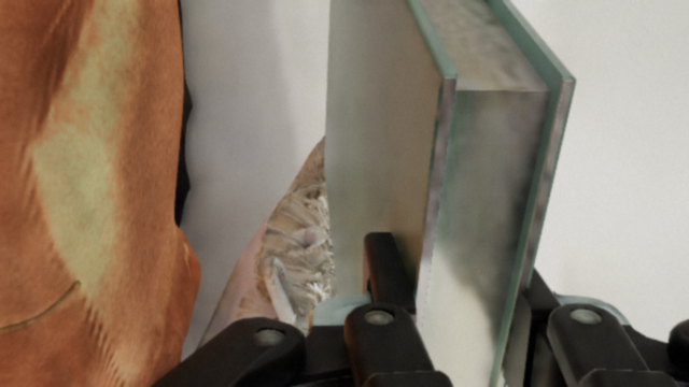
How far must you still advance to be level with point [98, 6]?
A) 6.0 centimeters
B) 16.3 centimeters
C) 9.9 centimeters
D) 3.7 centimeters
C
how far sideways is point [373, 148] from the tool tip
Left 1.2 centimeters.
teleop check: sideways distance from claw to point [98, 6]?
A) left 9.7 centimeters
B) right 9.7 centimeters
A
